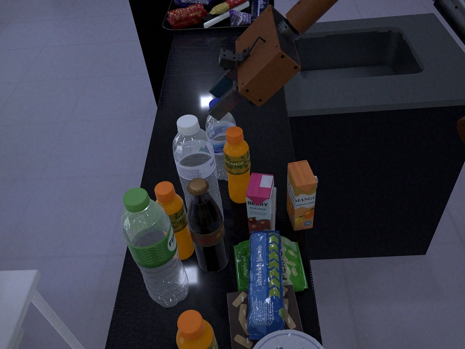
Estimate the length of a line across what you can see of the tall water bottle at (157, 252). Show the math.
Real size ≈ 6.0 cm
Edges: (135, 262), (177, 245)
Size in the image = √((177 - 135)² + (262 - 245)²) = 45 px
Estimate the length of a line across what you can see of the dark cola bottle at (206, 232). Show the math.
Real size ≈ 5.2 cm
Edges: (190, 236), (224, 228)
Size in the image = √((224 - 190)² + (236 - 228)²) = 35 px
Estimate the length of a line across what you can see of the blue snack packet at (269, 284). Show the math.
Real size ≈ 4.9 cm
Edges: (248, 285), (282, 284)
Size in the image = √((282 - 248)² + (285 - 284)²) = 34 px
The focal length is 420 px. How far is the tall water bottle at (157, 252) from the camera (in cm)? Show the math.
Depth = focal length × real size / size in the image = 420 × 6.0 / 45 = 56.0 cm
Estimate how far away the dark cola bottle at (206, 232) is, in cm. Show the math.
Depth = focal length × real size / size in the image = 420 × 5.2 / 35 = 62.4 cm
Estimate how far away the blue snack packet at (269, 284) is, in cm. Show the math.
Depth = focal length × real size / size in the image = 420 × 4.9 / 34 = 60.5 cm
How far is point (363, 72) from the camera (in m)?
1.87
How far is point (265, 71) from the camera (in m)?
0.60
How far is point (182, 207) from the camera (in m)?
0.64
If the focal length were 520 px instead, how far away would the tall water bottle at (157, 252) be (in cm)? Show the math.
Depth = focal length × real size / size in the image = 520 × 6.0 / 45 = 69.3 cm
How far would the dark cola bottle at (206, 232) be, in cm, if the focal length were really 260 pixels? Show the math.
Depth = focal length × real size / size in the image = 260 × 5.2 / 35 = 38.6 cm
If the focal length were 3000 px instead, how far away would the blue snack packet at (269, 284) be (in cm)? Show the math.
Depth = focal length × real size / size in the image = 3000 × 4.9 / 34 = 432.4 cm
